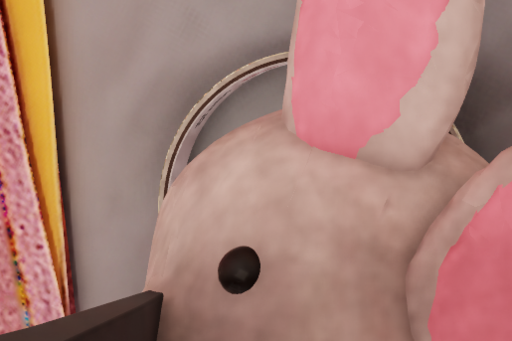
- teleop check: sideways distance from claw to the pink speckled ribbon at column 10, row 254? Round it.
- 4 inches to the left
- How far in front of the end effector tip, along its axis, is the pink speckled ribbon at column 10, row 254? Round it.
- approx. 4 inches
